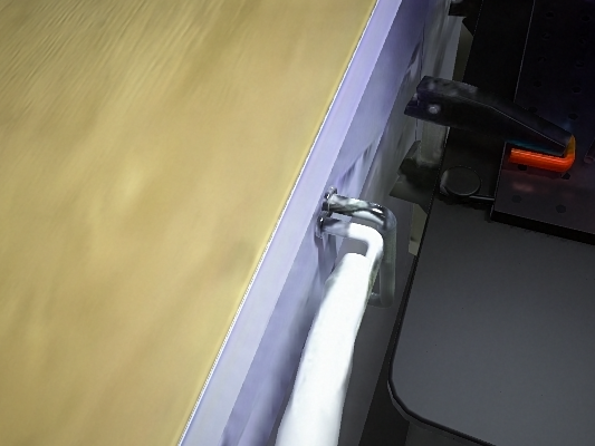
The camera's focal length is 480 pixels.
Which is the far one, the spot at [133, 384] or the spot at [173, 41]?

The spot at [173, 41].

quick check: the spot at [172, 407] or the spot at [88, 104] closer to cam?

The spot at [172, 407].

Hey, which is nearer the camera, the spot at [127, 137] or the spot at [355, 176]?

The spot at [127, 137].

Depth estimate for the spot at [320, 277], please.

0.28 metres.

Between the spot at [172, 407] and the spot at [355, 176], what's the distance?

0.21 metres.

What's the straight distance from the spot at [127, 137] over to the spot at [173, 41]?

0.05 metres.

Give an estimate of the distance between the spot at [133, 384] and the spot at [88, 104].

0.11 metres.

